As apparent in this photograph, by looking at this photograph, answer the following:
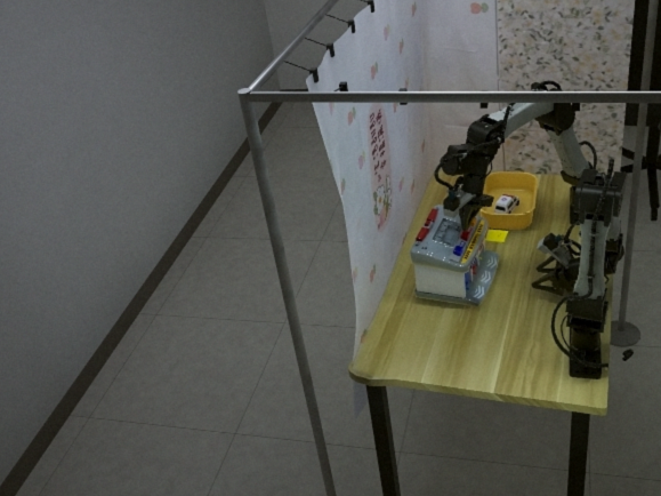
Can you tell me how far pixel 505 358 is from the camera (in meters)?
1.81

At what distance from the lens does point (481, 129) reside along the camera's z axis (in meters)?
1.89

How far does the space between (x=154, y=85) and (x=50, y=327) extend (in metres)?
1.25

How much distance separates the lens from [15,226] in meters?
2.60

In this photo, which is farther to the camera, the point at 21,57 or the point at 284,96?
the point at 21,57

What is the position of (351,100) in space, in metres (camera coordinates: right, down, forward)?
(0.034, -0.247, 1.267)

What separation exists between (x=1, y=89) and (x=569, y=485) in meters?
2.11

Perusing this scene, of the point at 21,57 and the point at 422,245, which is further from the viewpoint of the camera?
the point at 21,57

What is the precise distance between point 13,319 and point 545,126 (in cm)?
184.9

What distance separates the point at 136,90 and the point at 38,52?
663 millimetres

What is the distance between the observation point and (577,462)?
1829mm

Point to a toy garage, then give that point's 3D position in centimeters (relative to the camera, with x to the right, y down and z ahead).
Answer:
(460, 253), at (33.2, 1.3, 194.2)

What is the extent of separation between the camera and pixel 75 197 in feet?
9.60

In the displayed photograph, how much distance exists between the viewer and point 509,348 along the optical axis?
72.34 inches

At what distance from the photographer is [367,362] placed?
6.113 ft

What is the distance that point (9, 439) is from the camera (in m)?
2.61

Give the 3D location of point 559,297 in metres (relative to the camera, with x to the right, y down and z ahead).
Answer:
(0.591, 0.128, 1.961)

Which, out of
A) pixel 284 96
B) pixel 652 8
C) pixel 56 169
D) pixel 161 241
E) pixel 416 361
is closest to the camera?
pixel 284 96
